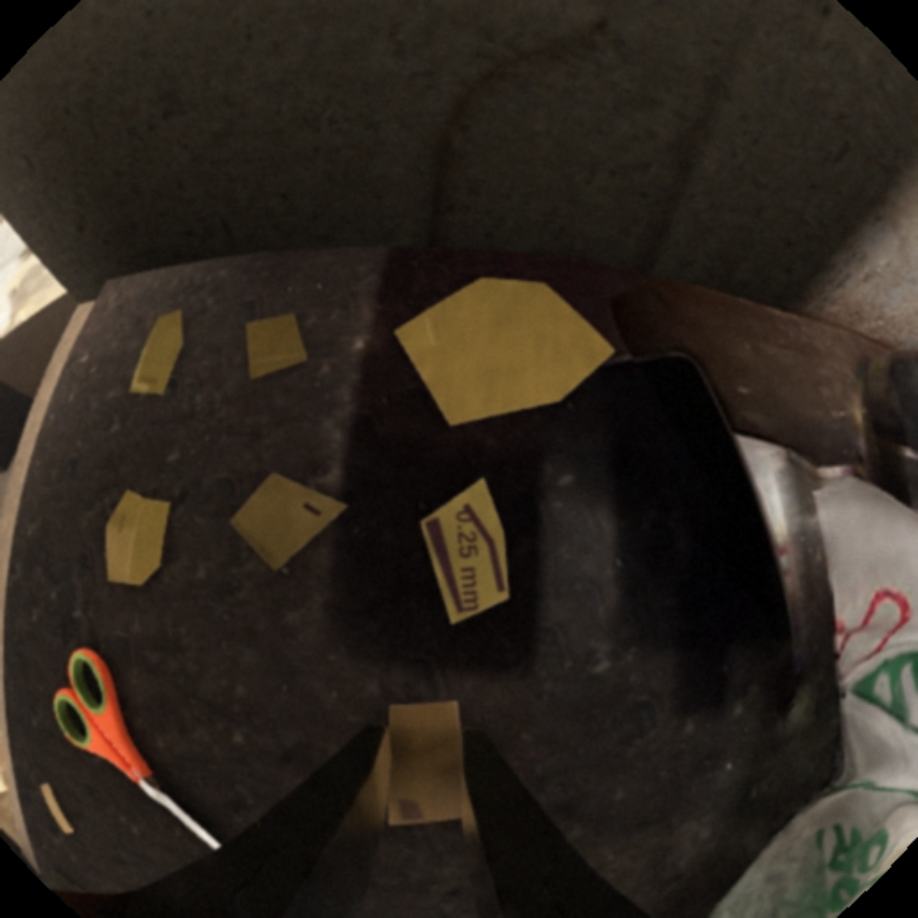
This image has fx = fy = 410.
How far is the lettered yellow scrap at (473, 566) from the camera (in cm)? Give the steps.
Real span ≈ 3.6 cm
Endpoints: (452, 498), (486, 607)
Apparent span = √((486 − 452)² + (607 − 498)²) = 114 px
Distance = focal length × real span ÷ apparent span = 410 × 3.6 ÷ 114 = 12.9 cm
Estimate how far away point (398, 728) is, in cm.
7.0
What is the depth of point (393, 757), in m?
0.07
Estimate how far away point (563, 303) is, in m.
0.16
